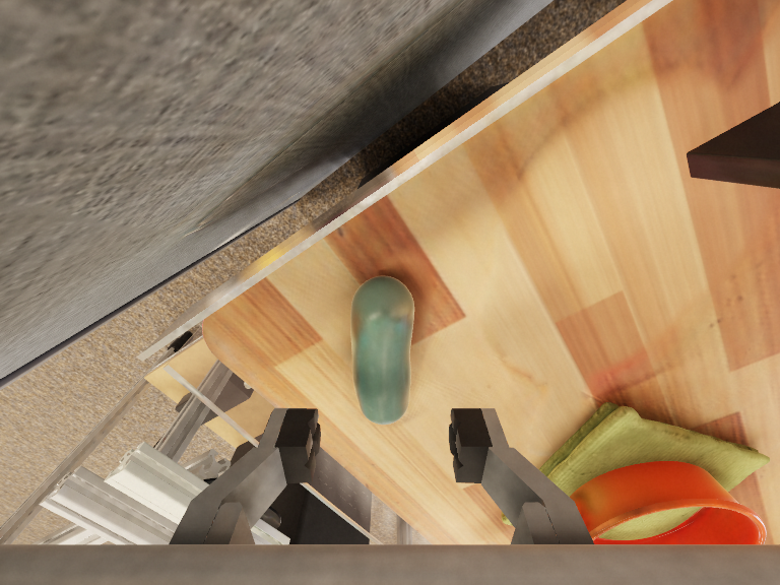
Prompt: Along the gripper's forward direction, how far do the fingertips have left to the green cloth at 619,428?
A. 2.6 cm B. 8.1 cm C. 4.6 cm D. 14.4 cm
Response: A

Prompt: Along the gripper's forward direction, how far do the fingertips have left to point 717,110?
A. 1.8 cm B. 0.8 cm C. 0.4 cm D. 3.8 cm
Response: D

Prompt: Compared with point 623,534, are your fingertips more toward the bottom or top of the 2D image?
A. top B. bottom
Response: A

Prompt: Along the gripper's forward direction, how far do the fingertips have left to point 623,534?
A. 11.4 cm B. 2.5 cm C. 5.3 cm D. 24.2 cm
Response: B

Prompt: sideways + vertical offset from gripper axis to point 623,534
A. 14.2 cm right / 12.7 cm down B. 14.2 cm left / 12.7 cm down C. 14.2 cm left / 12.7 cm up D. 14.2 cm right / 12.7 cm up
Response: A

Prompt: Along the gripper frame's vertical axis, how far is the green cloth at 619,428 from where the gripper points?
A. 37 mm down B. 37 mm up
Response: A

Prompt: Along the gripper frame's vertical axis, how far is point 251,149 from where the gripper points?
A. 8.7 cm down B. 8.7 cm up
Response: B

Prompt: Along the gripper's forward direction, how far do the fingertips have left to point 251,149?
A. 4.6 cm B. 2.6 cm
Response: B

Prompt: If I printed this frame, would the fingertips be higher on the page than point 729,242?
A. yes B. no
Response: B

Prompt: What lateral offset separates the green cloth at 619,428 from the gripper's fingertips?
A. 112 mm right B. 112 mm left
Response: A

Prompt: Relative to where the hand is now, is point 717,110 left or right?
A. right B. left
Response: A

